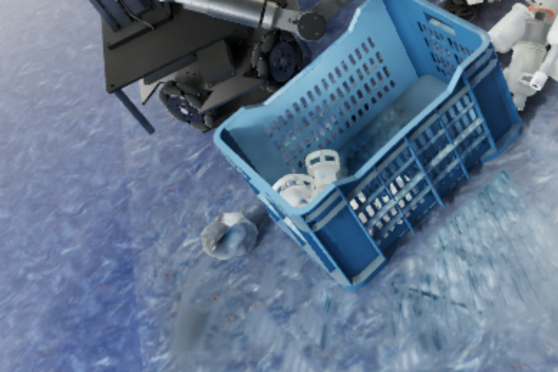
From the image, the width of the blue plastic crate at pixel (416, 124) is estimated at 2.0 ft.
